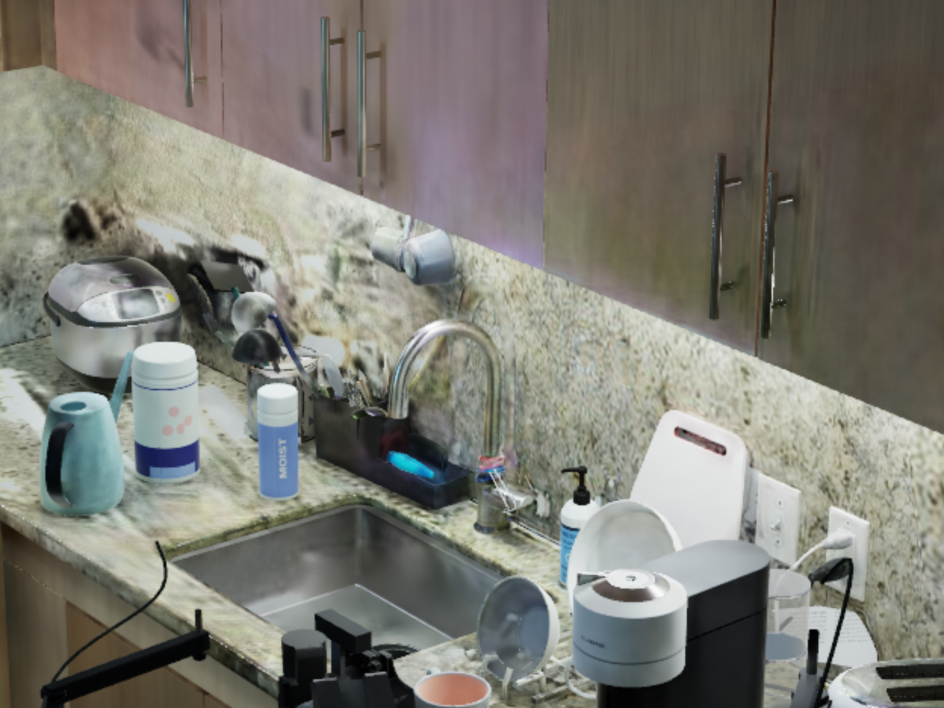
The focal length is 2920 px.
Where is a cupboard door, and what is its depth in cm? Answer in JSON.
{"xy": [628, 117], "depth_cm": 362.1}
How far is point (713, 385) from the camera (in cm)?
407.6
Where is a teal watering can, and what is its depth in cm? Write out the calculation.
Position in the image: (85, 484)
Edge pixels: (43, 429), (117, 434)
Size in pixels = sqrt((117 - 43)^2 + (434 - 429)^2) = 74 px
Real size: about 11.3 cm
Distance from the camera = focal length * real size / size in pixels = 2920 * 11.3 / 74 = 445.9 cm
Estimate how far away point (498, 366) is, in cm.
438.1
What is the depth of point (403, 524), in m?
4.542
